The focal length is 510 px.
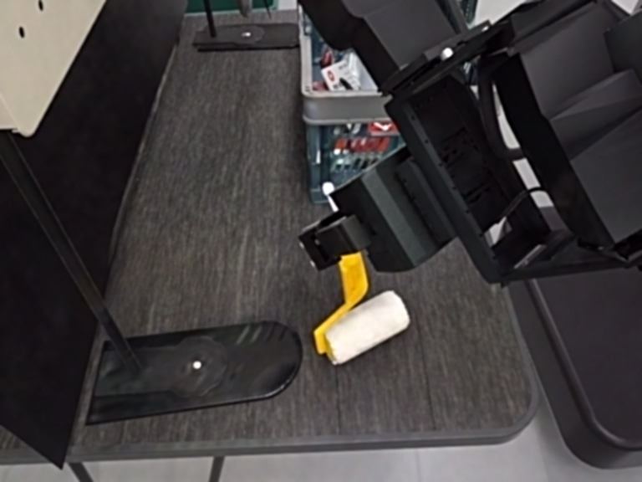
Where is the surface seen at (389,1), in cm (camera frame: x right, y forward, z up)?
(2.9, 21.8, 10.2)

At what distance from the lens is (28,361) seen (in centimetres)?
36.8

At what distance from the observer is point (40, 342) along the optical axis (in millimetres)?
385

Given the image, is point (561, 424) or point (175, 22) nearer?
point (175, 22)

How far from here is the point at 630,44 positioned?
15.7 cm

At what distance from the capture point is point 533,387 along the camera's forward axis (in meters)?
0.451

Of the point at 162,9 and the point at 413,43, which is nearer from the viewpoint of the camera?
the point at 413,43

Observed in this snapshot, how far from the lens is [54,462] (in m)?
0.401

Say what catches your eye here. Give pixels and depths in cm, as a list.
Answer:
- paint roller (379, 320): 46.0 cm

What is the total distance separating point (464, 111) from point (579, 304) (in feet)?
3.151

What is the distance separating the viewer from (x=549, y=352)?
102.7 cm

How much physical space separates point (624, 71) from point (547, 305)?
0.993 m

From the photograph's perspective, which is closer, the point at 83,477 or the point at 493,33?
the point at 493,33

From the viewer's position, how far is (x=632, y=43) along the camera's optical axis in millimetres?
157

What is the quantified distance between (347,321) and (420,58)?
299mm

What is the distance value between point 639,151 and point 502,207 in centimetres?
9.0

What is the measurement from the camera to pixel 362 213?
26.3 centimetres

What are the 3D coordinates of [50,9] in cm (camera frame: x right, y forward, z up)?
(-15.4, 29.0, 13.2)
